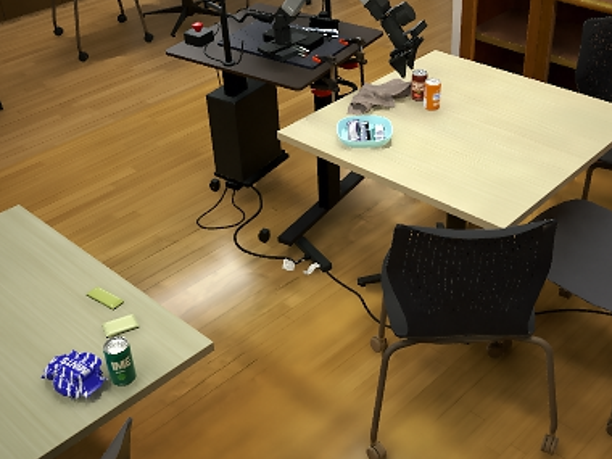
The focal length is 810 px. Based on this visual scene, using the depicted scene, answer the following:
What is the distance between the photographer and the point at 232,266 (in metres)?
3.349

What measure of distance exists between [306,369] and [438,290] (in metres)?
0.784

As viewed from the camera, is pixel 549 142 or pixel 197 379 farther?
pixel 197 379

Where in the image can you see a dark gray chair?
(438, 303)

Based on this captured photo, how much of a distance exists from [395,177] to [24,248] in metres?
1.096

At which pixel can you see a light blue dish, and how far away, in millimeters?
[372, 121], 2787 millimeters

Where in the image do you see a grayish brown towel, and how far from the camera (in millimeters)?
(366, 97), 2899 millimeters

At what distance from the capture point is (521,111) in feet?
9.269

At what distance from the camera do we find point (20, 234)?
236.3cm

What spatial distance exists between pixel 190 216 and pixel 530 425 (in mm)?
1798

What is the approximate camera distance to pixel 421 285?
7.286 ft

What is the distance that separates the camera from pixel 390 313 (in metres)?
2.431

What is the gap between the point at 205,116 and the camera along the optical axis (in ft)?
14.738

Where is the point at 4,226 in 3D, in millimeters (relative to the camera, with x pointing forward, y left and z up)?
(2401, 873, 9)

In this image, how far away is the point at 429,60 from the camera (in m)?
3.220

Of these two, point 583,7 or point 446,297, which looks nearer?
point 446,297

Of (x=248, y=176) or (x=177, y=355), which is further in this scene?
(x=248, y=176)

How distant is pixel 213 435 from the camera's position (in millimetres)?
2614

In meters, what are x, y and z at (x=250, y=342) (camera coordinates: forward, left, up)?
(2.965, 0.201, -0.409)

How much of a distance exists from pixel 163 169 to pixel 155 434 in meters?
1.705
